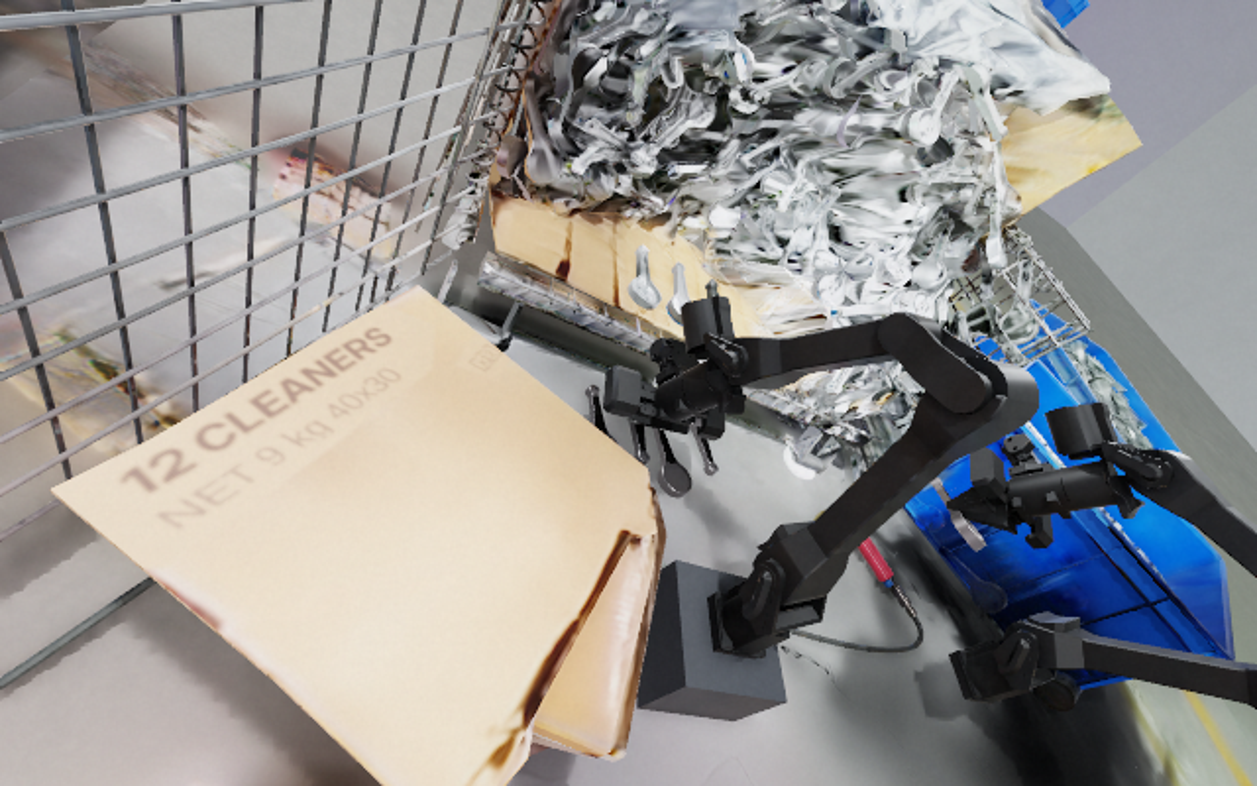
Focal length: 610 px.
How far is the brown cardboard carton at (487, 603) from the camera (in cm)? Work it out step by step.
Physical span ≈ 38.3 cm
Edge pixels: (241, 385), (630, 729)
Span in pixels = √((630 − 241)² + (729 − 385)²) = 519 px
Distance from the camera = focal length × physical span / span in pixels = 610 × 38.3 / 519 = 45.0 cm
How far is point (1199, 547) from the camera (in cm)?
123.4
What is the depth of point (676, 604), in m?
0.690
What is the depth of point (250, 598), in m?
0.364
